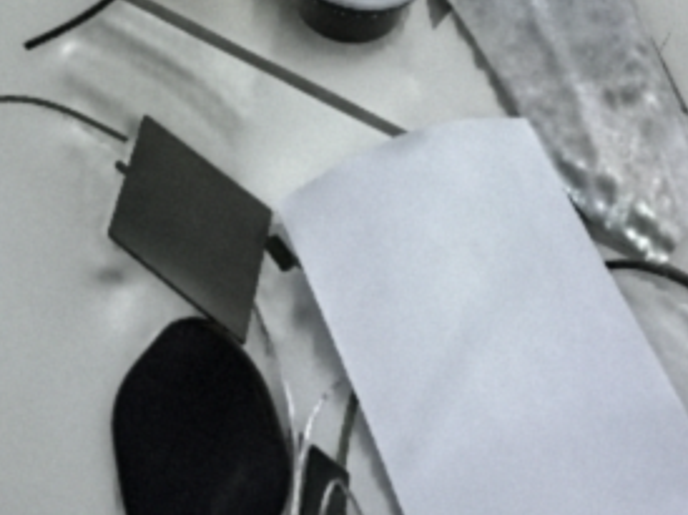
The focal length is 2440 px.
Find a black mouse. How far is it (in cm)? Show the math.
Pixel: (199, 433)
Endpoints: (110, 420), (280, 420)
Apparent span = 280 - 110 = 170 px
True span ≈ 10.9 cm
Depth = focal length × true span / apparent span = 2440 × 10.9 / 170 = 156.4 cm
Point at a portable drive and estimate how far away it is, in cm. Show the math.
Pixel: (204, 254)
Endpoints: (113, 164), (258, 278)
Apparent span = √((258 - 113)² + (278 - 164)²) = 184 px
True span ≈ 12.9 cm
Depth = focal length × true span / apparent span = 2440 × 12.9 / 184 = 171.1 cm
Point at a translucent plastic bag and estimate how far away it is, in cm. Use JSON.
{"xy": [623, 159], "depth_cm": 168.5}
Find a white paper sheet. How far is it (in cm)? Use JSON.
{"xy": [488, 275], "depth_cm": 161.9}
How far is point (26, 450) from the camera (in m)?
1.549
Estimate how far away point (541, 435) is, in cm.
157.2
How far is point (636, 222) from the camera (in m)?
1.661
